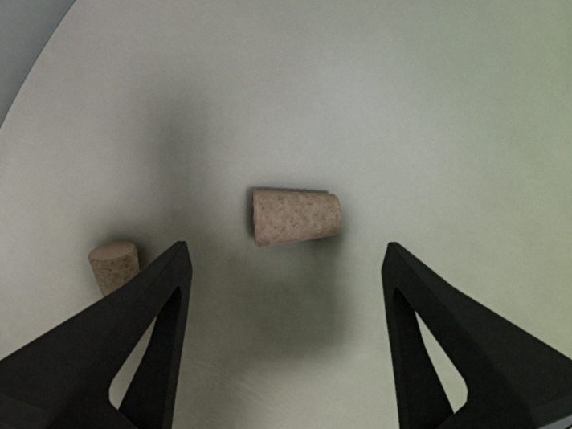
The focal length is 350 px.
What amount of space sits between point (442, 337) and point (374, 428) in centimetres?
15.1

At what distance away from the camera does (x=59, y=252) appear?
5.89 inches

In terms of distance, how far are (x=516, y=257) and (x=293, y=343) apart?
12.6cm

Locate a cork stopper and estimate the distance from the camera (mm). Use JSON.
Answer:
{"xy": [316, 208], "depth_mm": 131}

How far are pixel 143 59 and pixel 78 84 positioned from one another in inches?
1.37

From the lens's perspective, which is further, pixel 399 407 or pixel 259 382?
pixel 259 382

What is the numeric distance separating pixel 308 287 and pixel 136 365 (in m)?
0.10

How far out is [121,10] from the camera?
0.13 m

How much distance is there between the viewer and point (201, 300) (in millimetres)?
156

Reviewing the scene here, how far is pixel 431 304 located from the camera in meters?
0.08

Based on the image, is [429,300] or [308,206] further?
[308,206]

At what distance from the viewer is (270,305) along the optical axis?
0.16 m

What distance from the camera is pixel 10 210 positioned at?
0.472 ft

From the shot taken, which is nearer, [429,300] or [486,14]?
[429,300]

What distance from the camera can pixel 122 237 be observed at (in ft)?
0.49

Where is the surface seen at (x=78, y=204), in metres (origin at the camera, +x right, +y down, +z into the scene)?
(-0.098, -0.004, 0.145)

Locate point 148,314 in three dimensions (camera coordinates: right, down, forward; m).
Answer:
(-0.033, 0.024, 0.077)

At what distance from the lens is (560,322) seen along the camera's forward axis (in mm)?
171
